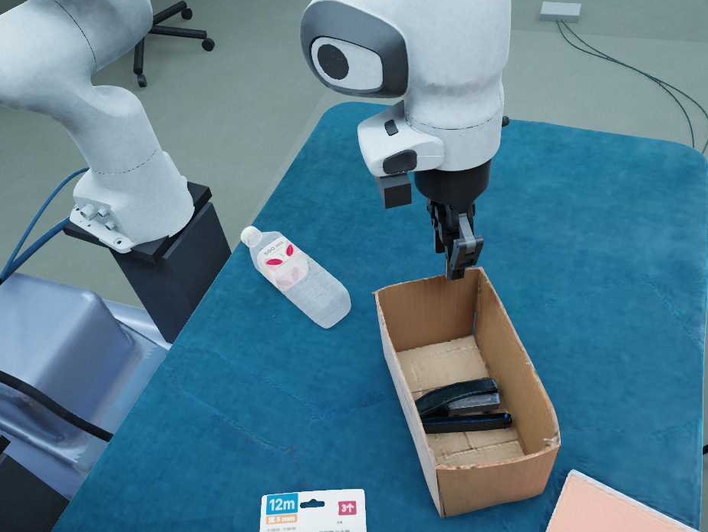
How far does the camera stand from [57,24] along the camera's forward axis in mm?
724

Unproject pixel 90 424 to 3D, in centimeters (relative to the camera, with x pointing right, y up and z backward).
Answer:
(-34.9, -21.0, -78.6)

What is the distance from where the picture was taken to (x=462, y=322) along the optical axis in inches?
31.35

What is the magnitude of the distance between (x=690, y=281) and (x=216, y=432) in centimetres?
68.6

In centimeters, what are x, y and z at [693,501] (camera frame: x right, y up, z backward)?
(37.4, -25.9, -66.7)

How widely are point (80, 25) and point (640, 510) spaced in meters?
0.868

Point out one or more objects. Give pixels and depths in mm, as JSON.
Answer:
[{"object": "clear plastic bottle", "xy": [268, 252], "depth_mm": 886}, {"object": "black stapler", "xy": [439, 420], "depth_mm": 719}]

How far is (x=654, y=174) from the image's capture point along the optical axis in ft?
3.264

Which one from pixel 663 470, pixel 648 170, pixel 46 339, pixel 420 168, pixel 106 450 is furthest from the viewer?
pixel 648 170

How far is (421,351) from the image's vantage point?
2.669 ft

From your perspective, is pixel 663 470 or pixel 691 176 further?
pixel 691 176

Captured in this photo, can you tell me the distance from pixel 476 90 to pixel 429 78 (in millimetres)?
40

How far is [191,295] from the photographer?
3.534ft

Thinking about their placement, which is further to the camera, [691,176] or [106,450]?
[691,176]

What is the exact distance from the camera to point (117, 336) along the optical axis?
38.55 inches

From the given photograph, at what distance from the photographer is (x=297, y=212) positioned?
102.1cm

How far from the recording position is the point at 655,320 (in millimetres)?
818

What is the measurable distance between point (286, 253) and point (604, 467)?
1.635 ft
